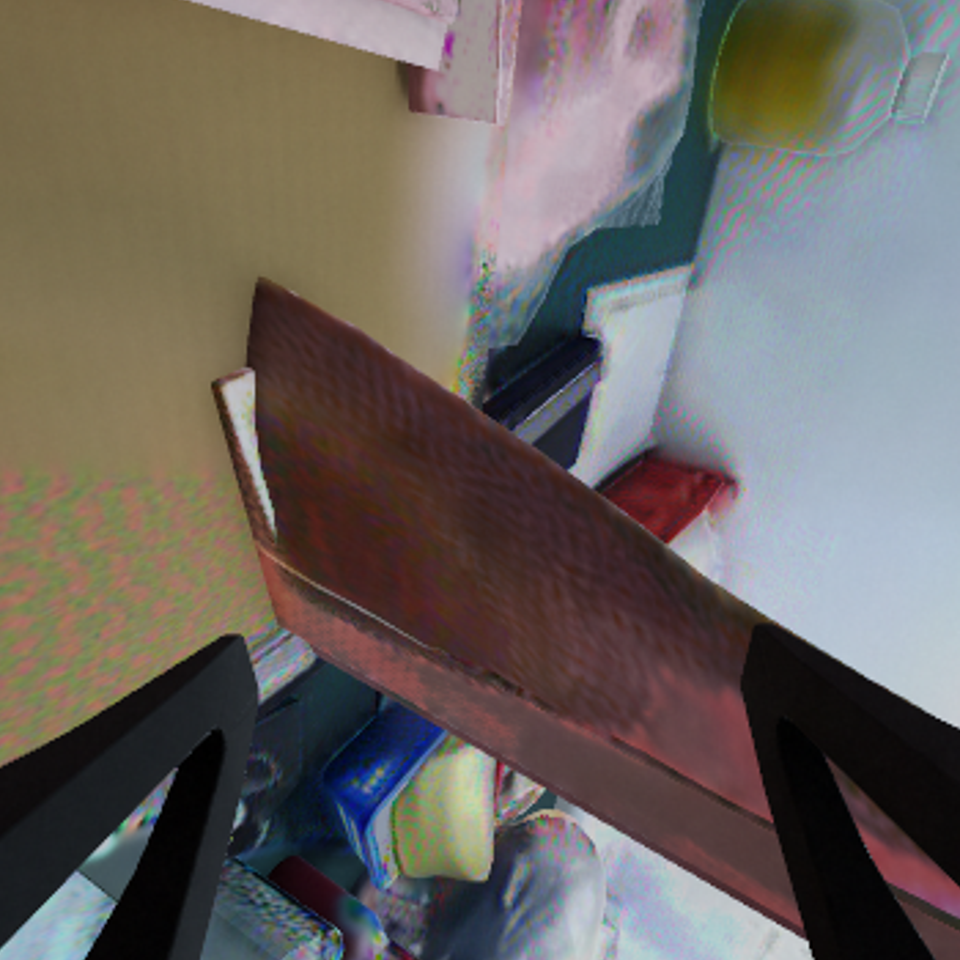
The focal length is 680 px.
Which way is pixel [275, 281] from the fingertips, left or right, and how far? Answer: About 2.9 inches left, I think.
How far must the end effector move forward until its tips are level with pixel [1, 497]? Answer: Pixel [1, 497]: 2.9 inches.
Looking at the image, how far left or right of the fingertips is pixel [209, 61]? Answer: About 3.0 inches left, I think.
How much lateral travel brings the tool tip in line with pixel [1, 497]? Answer: 5.1 inches left.
